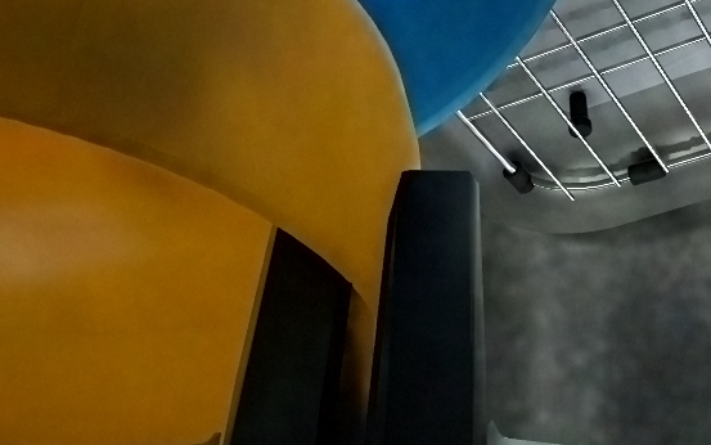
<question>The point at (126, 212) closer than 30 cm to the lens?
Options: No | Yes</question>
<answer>Yes</answer>
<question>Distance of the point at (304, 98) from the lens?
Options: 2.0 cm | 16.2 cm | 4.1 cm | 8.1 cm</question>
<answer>8.1 cm</answer>
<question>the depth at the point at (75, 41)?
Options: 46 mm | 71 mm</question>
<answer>71 mm</answer>
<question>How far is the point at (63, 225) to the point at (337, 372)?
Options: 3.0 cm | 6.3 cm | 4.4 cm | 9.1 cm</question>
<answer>6.3 cm</answer>
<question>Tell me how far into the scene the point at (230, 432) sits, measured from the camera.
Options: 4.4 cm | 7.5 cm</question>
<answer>7.5 cm</answer>
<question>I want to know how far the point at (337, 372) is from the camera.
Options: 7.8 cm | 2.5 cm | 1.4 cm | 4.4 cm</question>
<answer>7.8 cm</answer>
